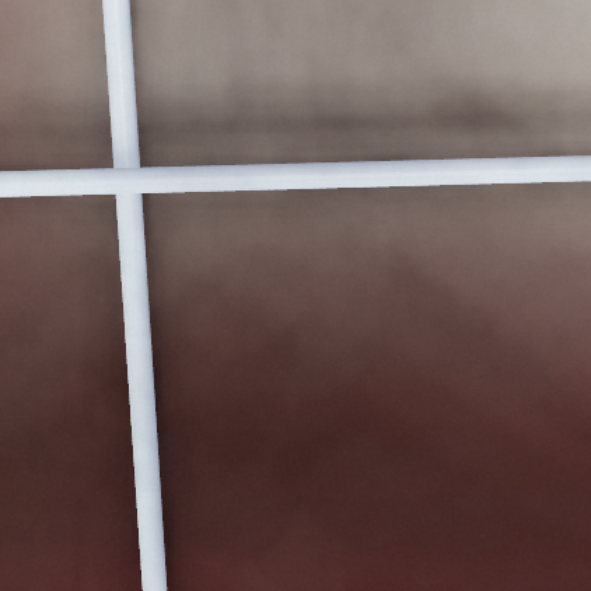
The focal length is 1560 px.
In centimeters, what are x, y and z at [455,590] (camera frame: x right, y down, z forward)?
(1.5, 2.7, 14.6)

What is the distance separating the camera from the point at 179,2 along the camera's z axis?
12.9cm

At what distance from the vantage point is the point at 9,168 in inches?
5.29

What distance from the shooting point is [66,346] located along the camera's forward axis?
139 mm

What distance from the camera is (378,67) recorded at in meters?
0.130

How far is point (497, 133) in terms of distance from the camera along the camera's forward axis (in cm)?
13.2

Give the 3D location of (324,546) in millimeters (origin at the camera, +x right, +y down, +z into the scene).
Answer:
(3, 23, 145)

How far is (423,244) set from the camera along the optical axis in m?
0.135

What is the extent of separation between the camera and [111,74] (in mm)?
129

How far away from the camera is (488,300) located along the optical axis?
137 millimetres

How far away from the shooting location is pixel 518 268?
0.445ft

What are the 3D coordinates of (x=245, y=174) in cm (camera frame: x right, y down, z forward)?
(-0.4, -1.0, 12.9)
